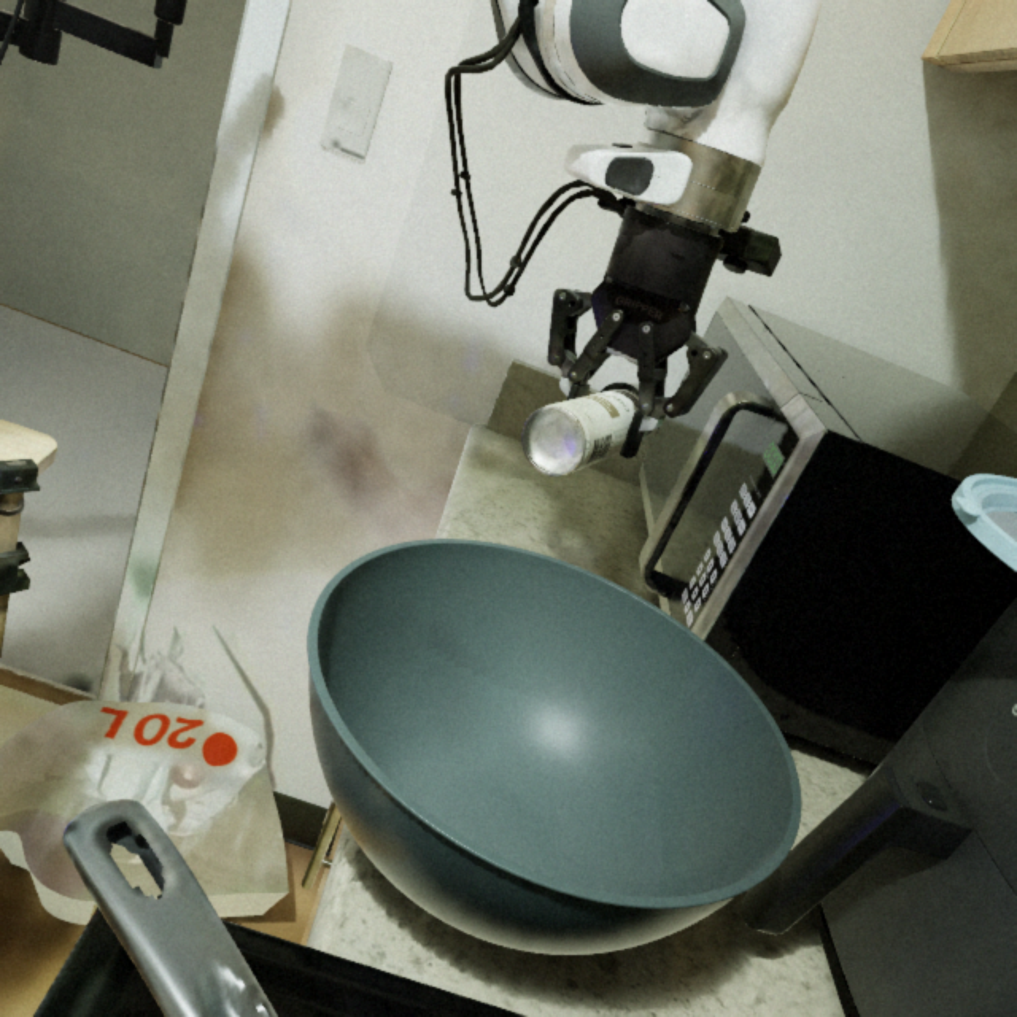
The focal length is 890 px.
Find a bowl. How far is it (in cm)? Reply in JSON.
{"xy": [568, 733], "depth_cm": 64.0}
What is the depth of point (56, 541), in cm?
203.2
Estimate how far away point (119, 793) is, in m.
1.252
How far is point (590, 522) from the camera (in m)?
1.056
